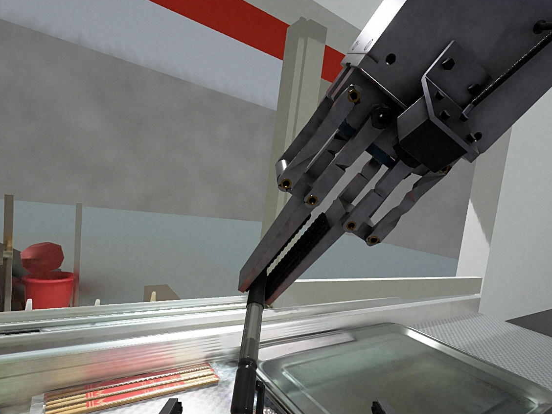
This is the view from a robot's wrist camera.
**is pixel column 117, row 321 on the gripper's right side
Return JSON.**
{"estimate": false}

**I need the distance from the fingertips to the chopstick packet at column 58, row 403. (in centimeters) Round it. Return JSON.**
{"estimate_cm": 29}

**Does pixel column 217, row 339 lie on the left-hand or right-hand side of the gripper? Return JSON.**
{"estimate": "left"}

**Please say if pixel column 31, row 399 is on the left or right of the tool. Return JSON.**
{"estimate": "left"}

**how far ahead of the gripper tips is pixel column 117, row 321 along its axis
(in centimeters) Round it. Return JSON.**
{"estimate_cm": 24}

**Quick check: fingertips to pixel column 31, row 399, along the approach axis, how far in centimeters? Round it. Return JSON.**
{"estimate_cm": 17}

